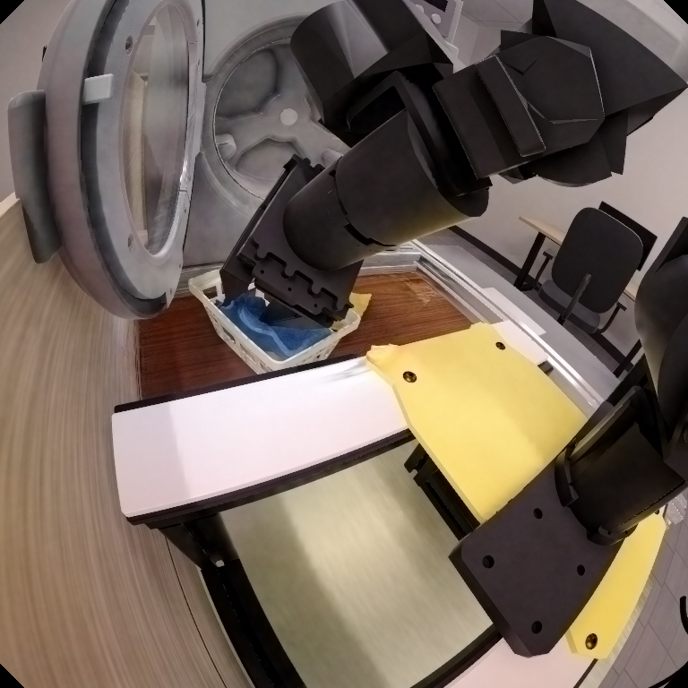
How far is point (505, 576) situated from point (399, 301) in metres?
0.40

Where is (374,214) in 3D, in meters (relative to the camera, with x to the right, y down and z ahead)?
(0.013, -0.056, 0.131)

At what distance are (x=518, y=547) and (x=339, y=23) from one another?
0.792 feet

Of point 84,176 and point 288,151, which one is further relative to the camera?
point 288,151

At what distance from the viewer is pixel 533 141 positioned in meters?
0.07

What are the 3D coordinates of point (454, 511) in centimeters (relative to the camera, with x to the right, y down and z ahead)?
(12.9, 19.5, 32.7)

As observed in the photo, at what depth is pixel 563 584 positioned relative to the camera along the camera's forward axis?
0.09m

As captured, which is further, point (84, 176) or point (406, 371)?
point (406, 371)

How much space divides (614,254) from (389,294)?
1.67 metres

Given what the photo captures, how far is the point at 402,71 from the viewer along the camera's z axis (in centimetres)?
9.5

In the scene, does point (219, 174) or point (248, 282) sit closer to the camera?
point (248, 282)

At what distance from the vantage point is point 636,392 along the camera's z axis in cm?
11.2

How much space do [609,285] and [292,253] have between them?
1959mm

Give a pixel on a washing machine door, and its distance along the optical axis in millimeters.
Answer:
(77, 166), 64 millimeters

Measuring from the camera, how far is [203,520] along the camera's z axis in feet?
0.50

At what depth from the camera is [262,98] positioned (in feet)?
1.15

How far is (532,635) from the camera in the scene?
0.07 m

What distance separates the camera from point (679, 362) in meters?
0.07
